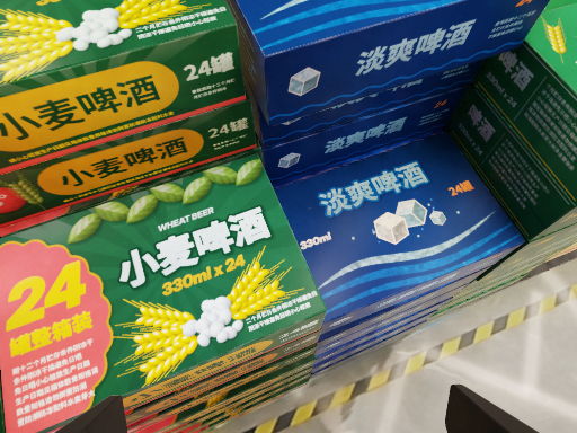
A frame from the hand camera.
Q1. farther from camera: the surface at (248,80) than the surface at (192,78)?
A1. yes

Q2. How far away does the surface at (384,38) sit from the point where this was shot? Report lengths in inches. A rough figure will do. Answer in a sentence.
A2. The depth is 18 inches.

Q3. Tell which is farther away: the surface at (391,179) or the surface at (222,265). Answer in a sentence.
A3. The surface at (391,179) is farther.

Q4. How far does the camera sit from the surface at (202,277)? Report lengths in inches. A rough figure will do. Answer in a sentence.
A4. I'd estimate 21 inches.

Q5. Roughly how far is the surface at (202,277) from the surface at (552,114) in the actual scene? Report lengths in inches. A rough figure will do. Tell me briefly.
A5. 22 inches

